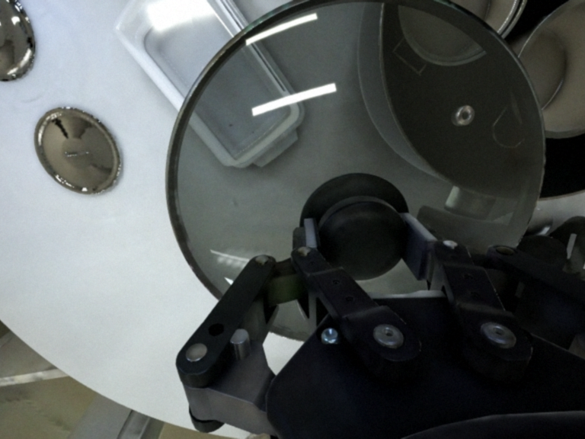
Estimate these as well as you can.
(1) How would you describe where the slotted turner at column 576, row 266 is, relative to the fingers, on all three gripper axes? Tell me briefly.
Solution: 11.1 in right, 3.9 in down and 4.9 in forward, gripper frame.
